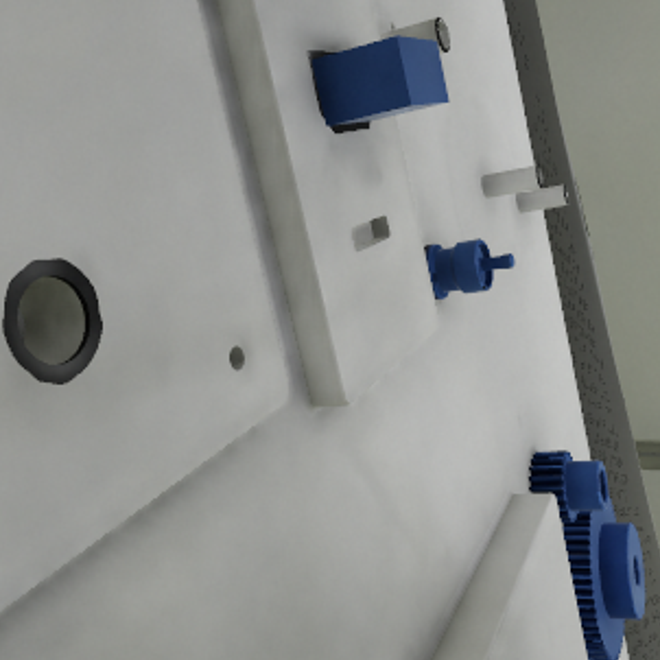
Planning a pinch grasp on the blue rectangular block at (376, 73): how wide is it, in mm?
Answer: 13mm
So how far away from us is the blue rectangular block at (376, 73) in this picture?
Options: 48mm | 136mm | 28mm | 80mm
Answer: 136mm
